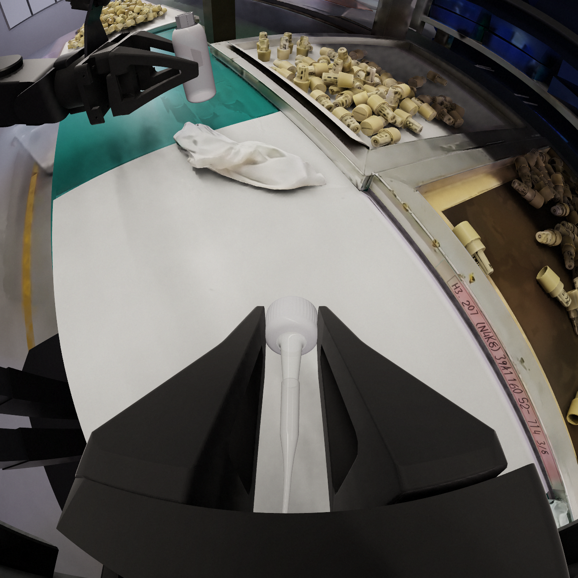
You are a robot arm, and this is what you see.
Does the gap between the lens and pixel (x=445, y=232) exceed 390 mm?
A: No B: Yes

A: No

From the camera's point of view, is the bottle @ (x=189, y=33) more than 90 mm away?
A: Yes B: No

A: Yes

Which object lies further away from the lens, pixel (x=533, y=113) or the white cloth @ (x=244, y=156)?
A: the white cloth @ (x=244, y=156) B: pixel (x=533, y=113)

B: pixel (x=533, y=113)

